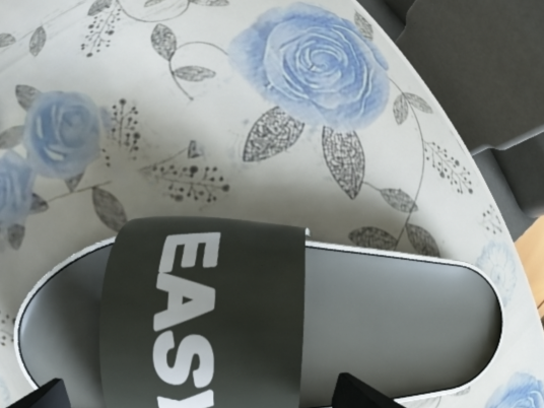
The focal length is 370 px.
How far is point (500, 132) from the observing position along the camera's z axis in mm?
342

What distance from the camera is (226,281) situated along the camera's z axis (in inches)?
4.87

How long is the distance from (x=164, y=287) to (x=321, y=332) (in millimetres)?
95

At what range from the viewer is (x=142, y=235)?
0.143m

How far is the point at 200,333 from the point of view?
0.117 m

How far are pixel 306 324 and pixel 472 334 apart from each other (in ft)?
0.364

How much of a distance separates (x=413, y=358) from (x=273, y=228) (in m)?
0.116

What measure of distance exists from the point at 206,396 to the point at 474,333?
0.173 metres

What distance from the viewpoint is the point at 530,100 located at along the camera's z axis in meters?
0.289

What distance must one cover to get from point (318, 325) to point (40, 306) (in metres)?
0.144

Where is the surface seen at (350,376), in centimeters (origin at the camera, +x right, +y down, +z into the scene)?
(2.6, 5.1, 10.3)

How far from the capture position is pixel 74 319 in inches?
6.18

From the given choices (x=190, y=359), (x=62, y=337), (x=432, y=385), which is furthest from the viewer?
(x=432, y=385)

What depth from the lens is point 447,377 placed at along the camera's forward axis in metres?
0.186

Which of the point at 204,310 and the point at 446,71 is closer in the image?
the point at 204,310

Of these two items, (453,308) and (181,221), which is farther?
(453,308)

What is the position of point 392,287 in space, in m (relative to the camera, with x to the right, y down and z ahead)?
(0.067, 0.043, 0.193)

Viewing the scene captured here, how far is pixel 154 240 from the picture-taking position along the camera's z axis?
140mm

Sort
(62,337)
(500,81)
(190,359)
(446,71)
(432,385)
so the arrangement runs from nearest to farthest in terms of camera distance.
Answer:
(190,359) < (62,337) < (432,385) < (500,81) < (446,71)

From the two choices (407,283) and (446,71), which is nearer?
(407,283)

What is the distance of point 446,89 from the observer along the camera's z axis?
0.386m

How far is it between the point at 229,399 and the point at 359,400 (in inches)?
1.88

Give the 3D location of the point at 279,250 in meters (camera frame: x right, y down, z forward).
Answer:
(0.003, 0.017, 0.134)
